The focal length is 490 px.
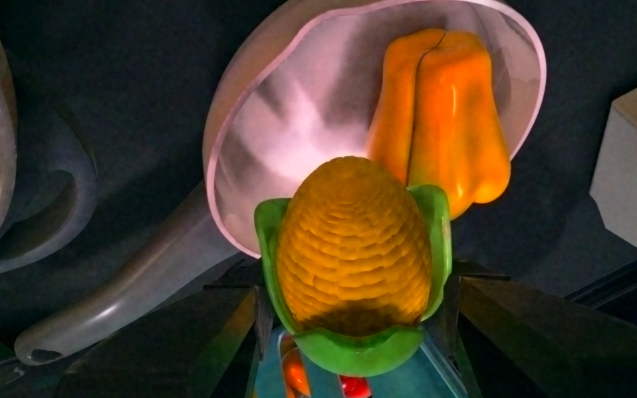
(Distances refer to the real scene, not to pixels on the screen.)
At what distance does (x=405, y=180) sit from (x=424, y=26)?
2.01 inches

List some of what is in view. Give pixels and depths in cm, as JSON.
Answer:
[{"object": "yellow orange toy food", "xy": [456, 139], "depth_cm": 14.5}]

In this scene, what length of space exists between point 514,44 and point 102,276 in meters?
0.18

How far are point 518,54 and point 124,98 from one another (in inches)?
4.87

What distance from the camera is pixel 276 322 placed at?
299 millimetres

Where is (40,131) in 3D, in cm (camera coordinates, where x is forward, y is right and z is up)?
(8.9, -5.1, 1.2)

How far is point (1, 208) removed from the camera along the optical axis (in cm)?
8.6

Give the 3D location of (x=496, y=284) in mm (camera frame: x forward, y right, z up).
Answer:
(113, 42, -20)

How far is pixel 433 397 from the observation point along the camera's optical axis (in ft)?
0.76

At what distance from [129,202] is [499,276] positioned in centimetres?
13.0

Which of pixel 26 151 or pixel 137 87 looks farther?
pixel 137 87

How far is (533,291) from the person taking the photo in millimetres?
108

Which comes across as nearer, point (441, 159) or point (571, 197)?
point (441, 159)

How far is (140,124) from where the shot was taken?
0.506 ft

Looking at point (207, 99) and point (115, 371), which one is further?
point (207, 99)

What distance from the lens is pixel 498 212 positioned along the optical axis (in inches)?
11.39

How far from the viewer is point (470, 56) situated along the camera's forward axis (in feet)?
0.45

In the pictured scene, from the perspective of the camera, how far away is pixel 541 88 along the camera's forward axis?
0.16 metres
